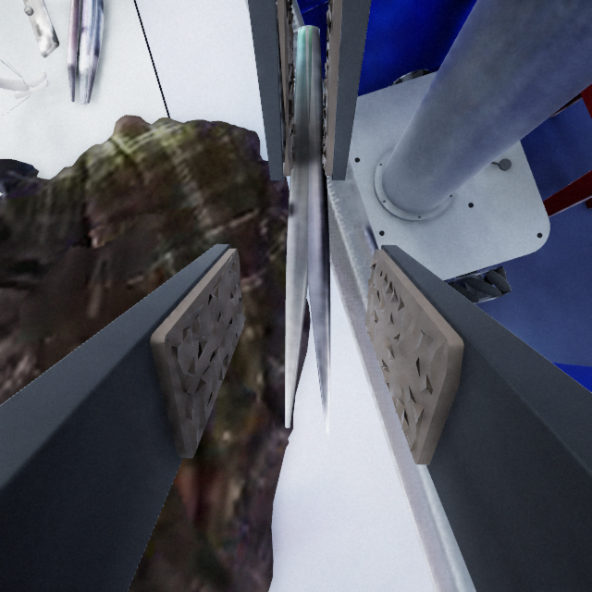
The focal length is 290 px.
distance from the long metal tweezers at column 316, row 271 to pixel column 191, row 132?
Answer: Approx. 16.6 cm.
What's the camera depth reading for the long metal tweezers at column 316, row 271?
Answer: Approx. 10.4 cm.
How far does the camera sit from pixel column 301, row 531?
Answer: Approx. 19.4 cm.
Estimate depth: pixel column 379, row 138.
Answer: Approx. 68.8 cm.
